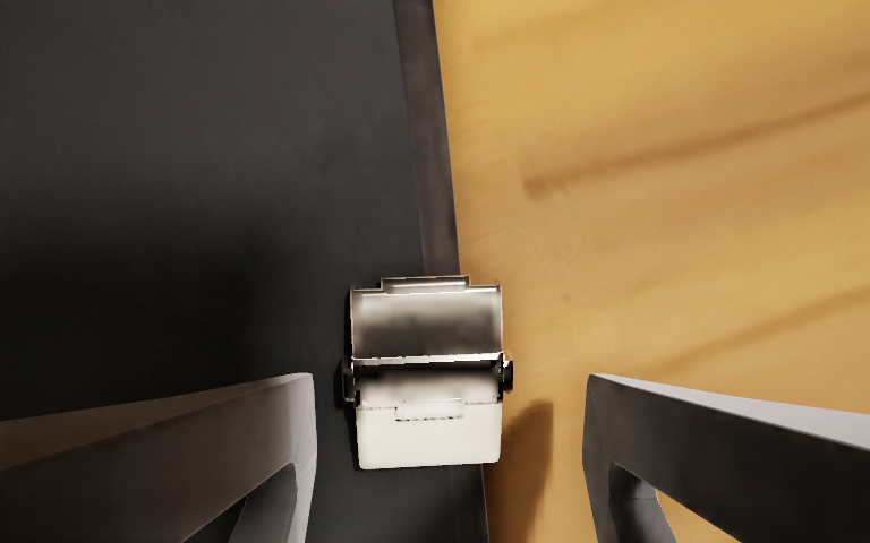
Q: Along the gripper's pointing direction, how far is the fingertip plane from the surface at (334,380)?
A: 0.7 cm
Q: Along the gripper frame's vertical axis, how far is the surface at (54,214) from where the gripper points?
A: up by 2.9 cm
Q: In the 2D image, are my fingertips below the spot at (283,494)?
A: no
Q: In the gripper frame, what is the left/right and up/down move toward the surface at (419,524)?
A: left by 0.5 cm, down by 2.4 cm
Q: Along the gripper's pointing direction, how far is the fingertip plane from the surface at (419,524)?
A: 0.8 cm
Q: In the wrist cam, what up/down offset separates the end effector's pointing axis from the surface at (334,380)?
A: up by 0.2 cm
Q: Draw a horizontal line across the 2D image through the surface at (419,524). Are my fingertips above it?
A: yes
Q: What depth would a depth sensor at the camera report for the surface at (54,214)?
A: 9.8 cm
